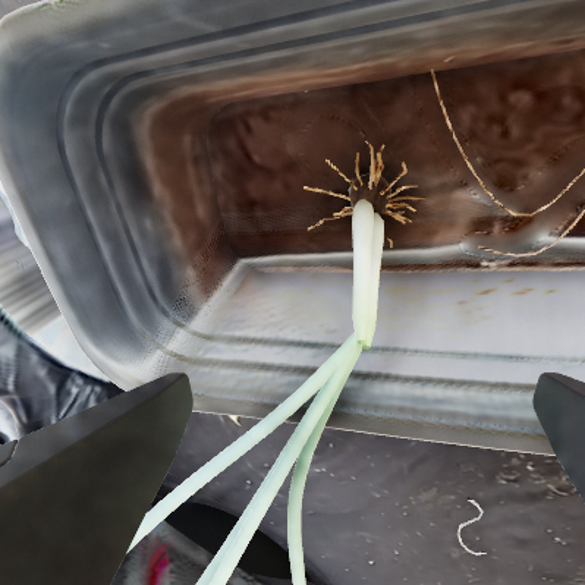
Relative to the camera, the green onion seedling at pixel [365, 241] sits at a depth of fifteen centimetres.
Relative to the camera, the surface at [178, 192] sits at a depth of twenty centimetres.
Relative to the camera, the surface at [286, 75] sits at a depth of fifteen centimetres.
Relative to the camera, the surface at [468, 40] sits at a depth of twelve centimetres.
